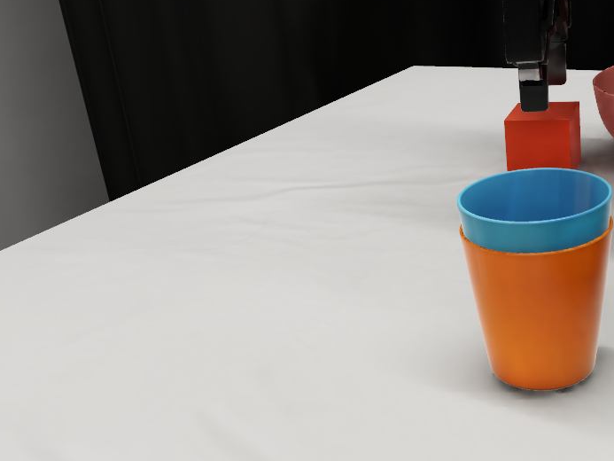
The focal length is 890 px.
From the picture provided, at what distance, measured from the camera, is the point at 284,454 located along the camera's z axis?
44.6cm

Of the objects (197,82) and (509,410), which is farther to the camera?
(197,82)

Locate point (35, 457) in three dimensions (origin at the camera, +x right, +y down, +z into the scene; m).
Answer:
(-0.143, 0.120, 0.480)

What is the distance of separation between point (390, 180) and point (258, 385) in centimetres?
34.1

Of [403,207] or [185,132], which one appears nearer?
[403,207]

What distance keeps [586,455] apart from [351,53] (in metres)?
1.229

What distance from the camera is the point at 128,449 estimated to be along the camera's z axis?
0.472 metres

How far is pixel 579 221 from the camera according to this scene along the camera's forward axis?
413mm

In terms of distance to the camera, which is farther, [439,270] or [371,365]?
[439,270]

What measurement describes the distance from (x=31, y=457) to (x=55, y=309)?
0.187 meters

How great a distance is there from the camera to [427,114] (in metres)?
0.996

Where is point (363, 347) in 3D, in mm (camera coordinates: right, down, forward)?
(34, 70, 533)

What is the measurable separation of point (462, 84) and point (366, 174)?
0.325m

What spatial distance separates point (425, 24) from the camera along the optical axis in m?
1.451

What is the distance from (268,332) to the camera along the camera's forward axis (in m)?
0.570

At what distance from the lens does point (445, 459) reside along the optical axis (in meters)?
0.422

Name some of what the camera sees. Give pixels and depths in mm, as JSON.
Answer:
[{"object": "blue cup", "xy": [568, 201], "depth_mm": 474}, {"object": "orange cup", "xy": [532, 349], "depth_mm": 445}]

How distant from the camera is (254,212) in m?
0.783
